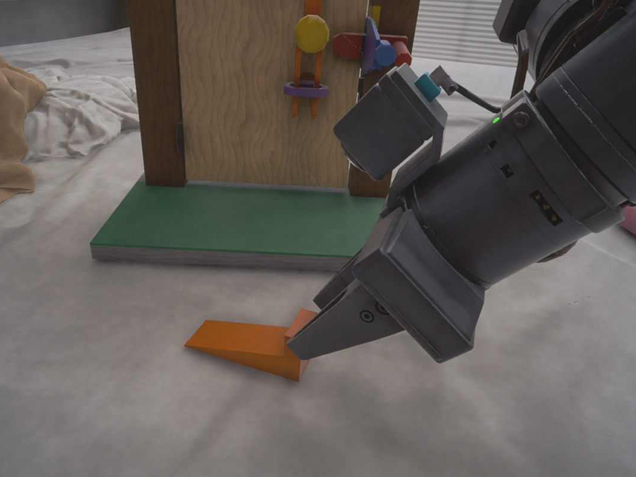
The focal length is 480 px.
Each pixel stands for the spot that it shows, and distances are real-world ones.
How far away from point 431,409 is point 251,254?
16.8 cm

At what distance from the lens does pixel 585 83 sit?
158mm

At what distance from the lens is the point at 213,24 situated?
0.38 metres

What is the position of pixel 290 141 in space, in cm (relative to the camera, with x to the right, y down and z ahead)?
(-2.5, -8.6, 42.8)

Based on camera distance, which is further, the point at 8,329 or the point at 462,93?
the point at 8,329

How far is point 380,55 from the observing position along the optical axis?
13.00 inches

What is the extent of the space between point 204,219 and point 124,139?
27.3cm

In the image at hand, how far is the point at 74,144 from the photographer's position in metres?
0.55

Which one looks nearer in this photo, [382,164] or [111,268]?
[382,164]

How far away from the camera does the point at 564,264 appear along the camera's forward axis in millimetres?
388

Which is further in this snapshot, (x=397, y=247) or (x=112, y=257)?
(x=112, y=257)

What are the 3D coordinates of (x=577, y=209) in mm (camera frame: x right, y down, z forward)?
(86, -10, 165)

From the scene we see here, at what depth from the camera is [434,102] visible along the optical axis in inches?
7.76

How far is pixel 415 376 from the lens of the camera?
274mm

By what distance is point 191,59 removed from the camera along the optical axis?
0.39 meters

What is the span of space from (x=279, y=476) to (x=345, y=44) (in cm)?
31.3

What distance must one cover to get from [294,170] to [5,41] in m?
1.25
